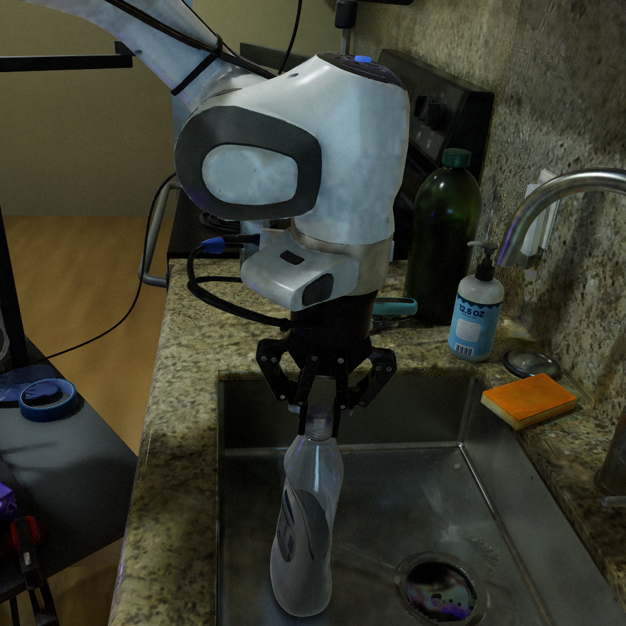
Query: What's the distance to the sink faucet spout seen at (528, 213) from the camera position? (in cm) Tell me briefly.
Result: Around 68.0 cm.
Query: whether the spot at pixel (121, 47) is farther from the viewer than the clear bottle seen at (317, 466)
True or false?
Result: True.
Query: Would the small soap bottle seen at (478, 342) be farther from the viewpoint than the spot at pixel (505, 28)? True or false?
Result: False.
